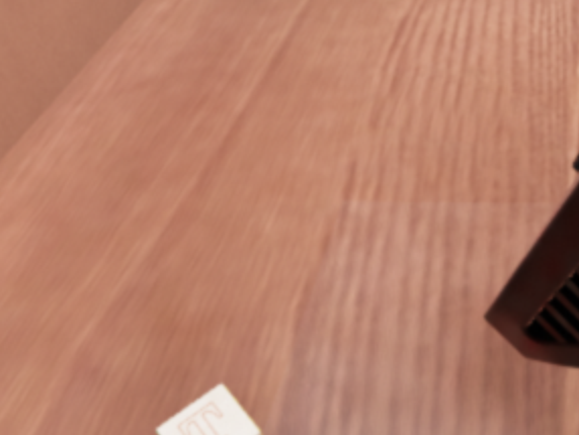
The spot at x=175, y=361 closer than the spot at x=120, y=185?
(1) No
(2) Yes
2
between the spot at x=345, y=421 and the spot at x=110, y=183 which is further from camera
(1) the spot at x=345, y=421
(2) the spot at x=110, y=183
2
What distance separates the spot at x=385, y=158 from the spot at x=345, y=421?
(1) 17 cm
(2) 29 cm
1
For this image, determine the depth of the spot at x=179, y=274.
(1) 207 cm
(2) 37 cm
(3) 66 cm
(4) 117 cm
2
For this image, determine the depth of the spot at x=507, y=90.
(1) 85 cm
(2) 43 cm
2
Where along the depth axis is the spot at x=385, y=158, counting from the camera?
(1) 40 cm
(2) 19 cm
1
